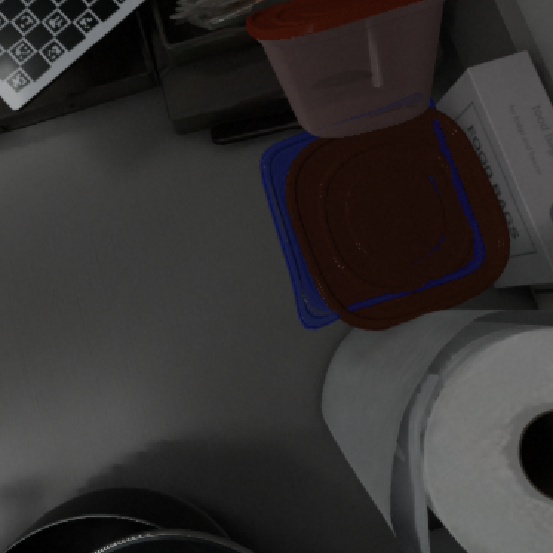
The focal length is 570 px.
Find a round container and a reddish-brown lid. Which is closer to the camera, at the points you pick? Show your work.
Round container: pixel (337, 83), depth ≈ 43.0 cm
Reddish-brown lid: pixel (362, 217), depth ≈ 47.8 cm
Comparison: 43.0 < 47.8
Closer: round container
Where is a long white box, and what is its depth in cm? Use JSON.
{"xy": [506, 119], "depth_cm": 45.3}
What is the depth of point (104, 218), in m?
0.579
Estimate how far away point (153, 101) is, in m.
0.600
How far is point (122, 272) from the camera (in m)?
0.568
